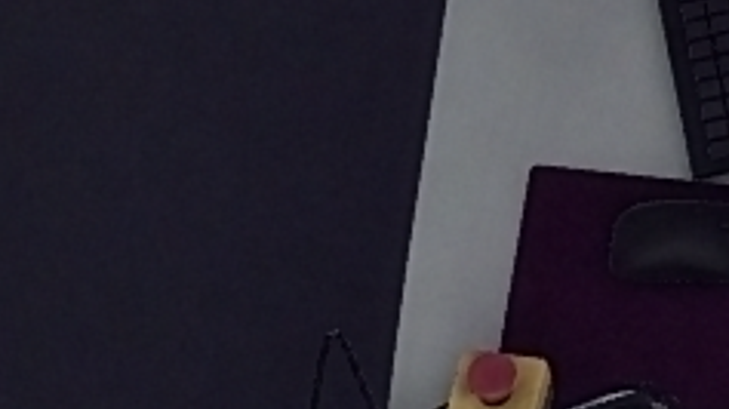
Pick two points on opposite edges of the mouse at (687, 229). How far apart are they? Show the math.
Actual size: about 6.4 cm
Endpoints: (687, 200), (687, 279)
Size in the image = 279 - 200 = 79 px
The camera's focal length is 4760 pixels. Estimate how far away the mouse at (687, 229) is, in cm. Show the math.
Distance from the camera = focal length * actual size / size in the image = 4760 * 6.4 / 79 = 385.6 cm
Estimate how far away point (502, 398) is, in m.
3.758
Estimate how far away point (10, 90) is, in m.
4.789
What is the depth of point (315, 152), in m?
4.760
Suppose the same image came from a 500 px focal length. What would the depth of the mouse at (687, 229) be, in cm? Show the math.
Distance from the camera = focal length * actual size / size in the image = 500 * 6.4 / 79 = 40.5 cm
